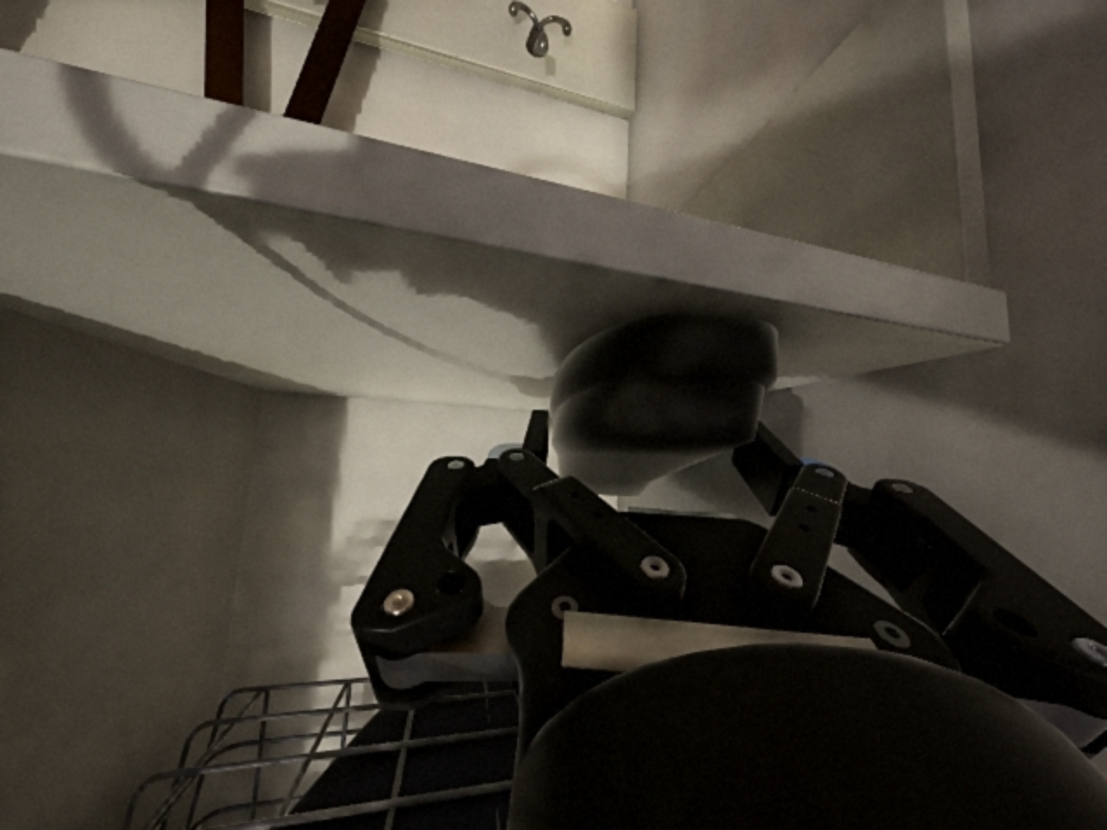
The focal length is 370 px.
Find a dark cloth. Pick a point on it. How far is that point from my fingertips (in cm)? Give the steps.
Where the fingertips would meet: at (638, 423), depth ≈ 17.2 cm
Dark cloth: at (422, 775), depth ≈ 20.9 cm
Forward = object depth - fingertip depth = 20.9 - 17.2 = 3.7 cm
Right of the fingertips ≈ -11.3 cm
Down from the fingertips ≈ 20.1 cm
Straight-line distance = √(forward² + right² + down²) = √(3.7² + (-11.3)² + 20.1²) = 23.4 cm
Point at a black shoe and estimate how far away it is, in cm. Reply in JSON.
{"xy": [620, 408], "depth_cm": 12.4}
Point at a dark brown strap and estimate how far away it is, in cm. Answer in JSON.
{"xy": [334, 45], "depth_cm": 33.0}
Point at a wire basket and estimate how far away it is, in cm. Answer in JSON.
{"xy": [268, 822], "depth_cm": 17.5}
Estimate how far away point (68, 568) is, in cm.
17.3
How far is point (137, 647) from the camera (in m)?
0.216
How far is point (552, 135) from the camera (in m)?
0.427
